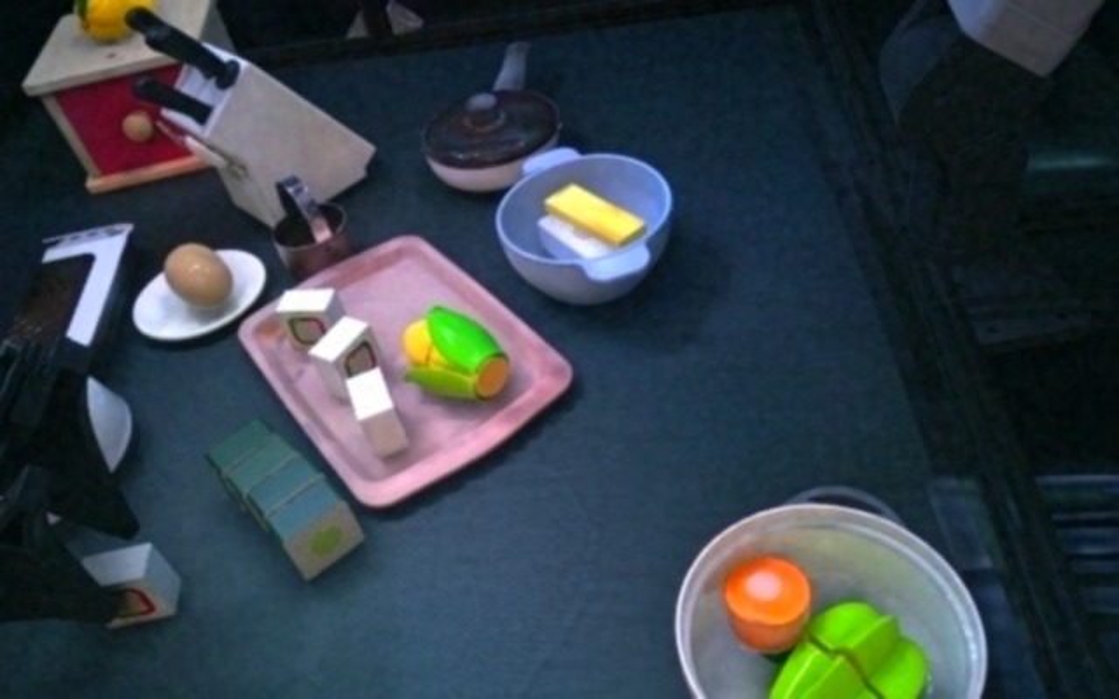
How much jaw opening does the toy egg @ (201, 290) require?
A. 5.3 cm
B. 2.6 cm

A.

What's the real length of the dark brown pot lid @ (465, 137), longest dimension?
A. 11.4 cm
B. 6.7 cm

A.

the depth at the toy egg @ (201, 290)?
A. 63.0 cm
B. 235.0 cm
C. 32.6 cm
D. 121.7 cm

A.

